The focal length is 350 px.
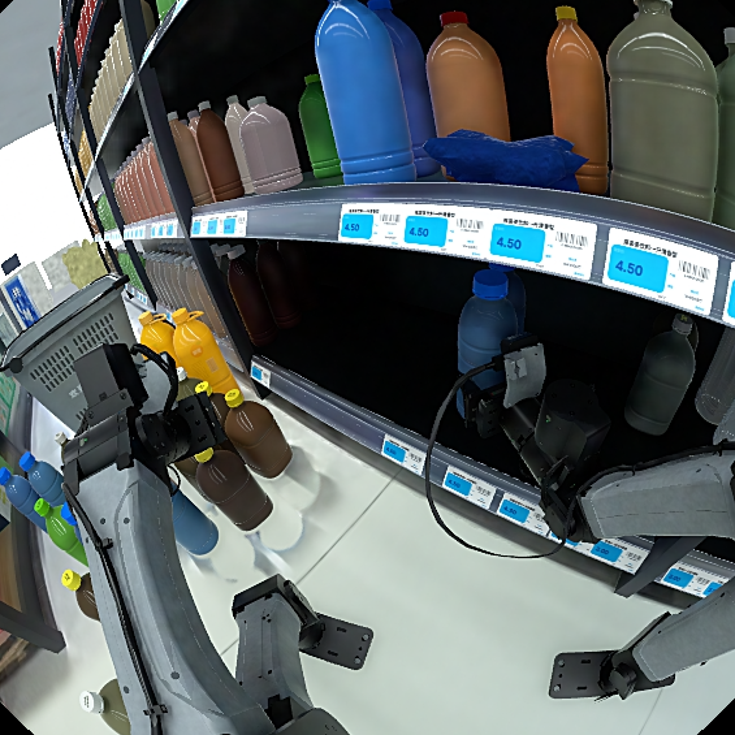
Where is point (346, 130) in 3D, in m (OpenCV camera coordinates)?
(-0.022, -0.252, 0.309)

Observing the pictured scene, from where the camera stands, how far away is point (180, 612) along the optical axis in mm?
133

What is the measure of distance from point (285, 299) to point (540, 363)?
0.650m

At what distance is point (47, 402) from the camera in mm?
685

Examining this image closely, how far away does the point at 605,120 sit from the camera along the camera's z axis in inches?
8.21

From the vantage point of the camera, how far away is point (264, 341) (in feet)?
2.762

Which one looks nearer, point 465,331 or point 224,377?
point 465,331

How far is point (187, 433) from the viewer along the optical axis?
35.2 centimetres

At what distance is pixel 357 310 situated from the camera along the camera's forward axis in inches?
36.05

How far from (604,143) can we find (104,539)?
0.482 metres

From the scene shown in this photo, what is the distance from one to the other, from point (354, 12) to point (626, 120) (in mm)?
285

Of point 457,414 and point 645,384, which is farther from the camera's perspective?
point 457,414

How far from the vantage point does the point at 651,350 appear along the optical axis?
387 millimetres

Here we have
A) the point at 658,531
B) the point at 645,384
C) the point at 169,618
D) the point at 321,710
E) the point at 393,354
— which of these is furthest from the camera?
the point at 393,354

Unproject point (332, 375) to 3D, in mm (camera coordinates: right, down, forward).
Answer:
(-73, 16, 719)

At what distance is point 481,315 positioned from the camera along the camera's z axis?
39.3 cm

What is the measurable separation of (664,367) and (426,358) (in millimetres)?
454
